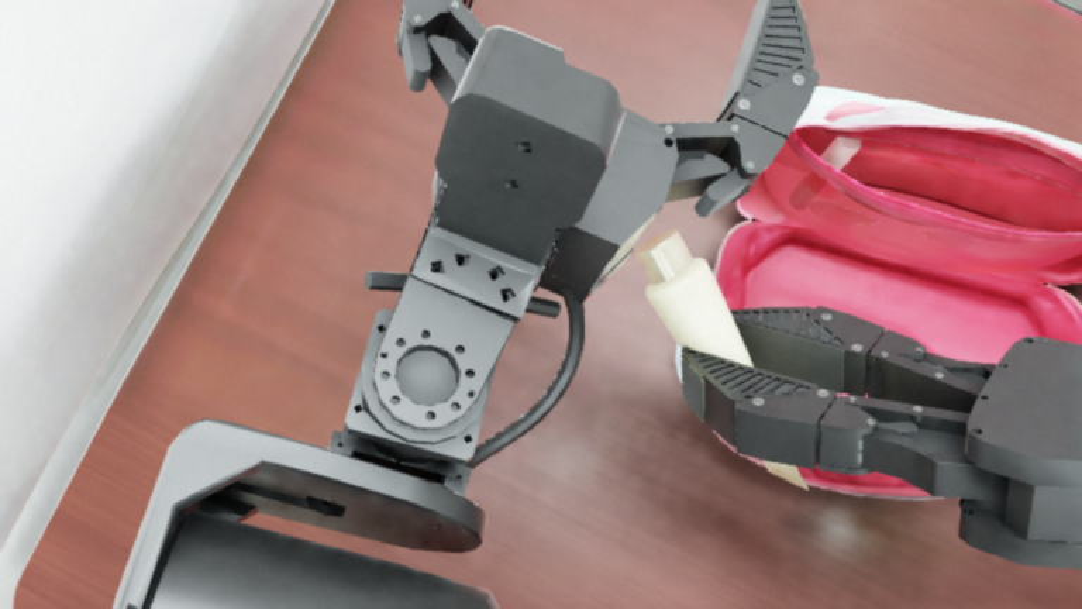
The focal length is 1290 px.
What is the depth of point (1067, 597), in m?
0.736
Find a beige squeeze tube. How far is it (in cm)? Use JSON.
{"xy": [689, 310], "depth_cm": 57.3}
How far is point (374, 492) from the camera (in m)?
0.407
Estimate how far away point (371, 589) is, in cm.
40.1
